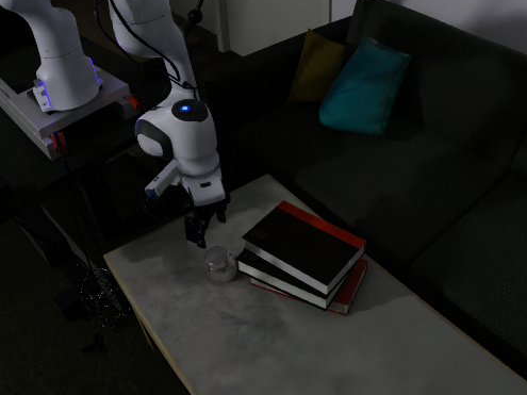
Edge to edge, how wide is the teal pillow at x=371, y=88? Roughly is fine. Answer in a sentence. My estimate is 0.2 m.
I'm trying to tell which is farther from the camera, the yellow cushion at x=317, y=64 or the red-spined black book at x=273, y=243. Answer in a sentence. It's the yellow cushion.
Could you tell me how far apart the teal pillow at x=371, y=88 and the red-spined black book at x=273, y=243 really are? Roughly is fine. Tell me briefly. Around 0.7 m, point to point.
how far between the black book at x=299, y=292 and the yellow cushion at x=317, y=64
Roughly is fine. Tell me briefly. About 0.9 m apart.
